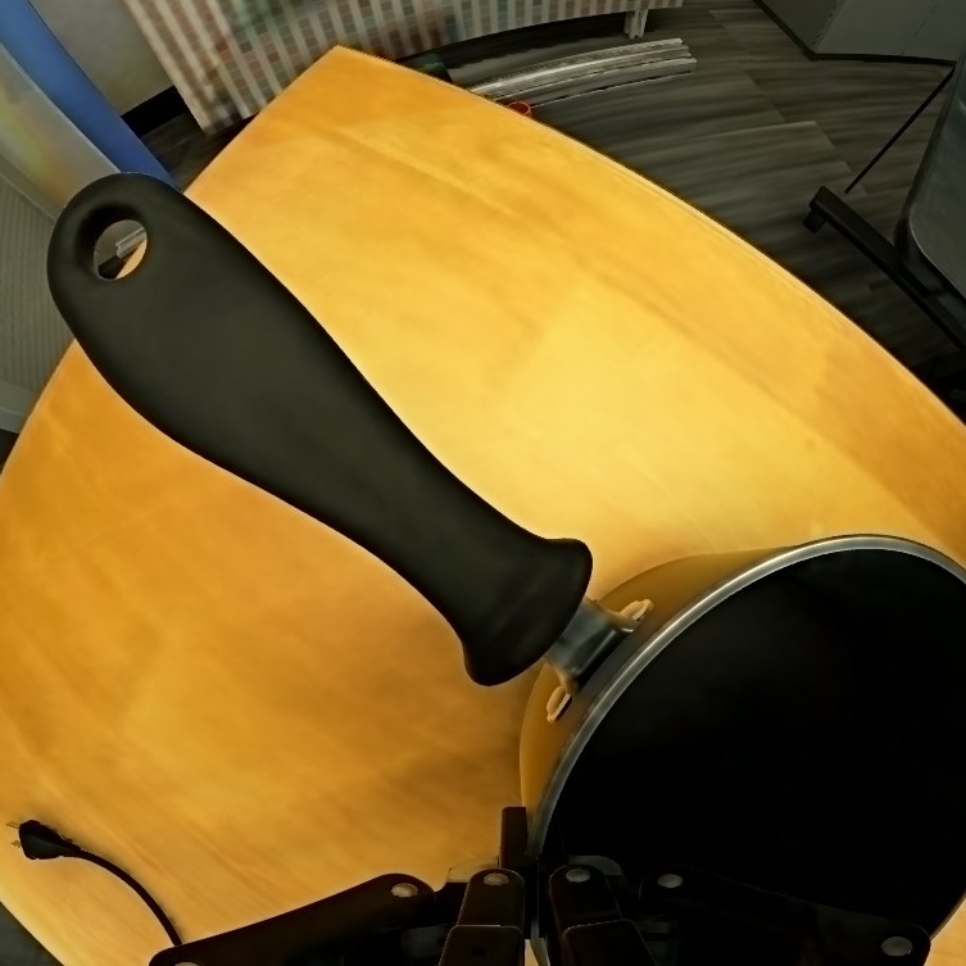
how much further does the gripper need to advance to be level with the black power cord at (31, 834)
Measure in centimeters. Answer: about 5.5 cm
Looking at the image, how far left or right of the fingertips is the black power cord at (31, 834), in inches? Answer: left: 10.5 in
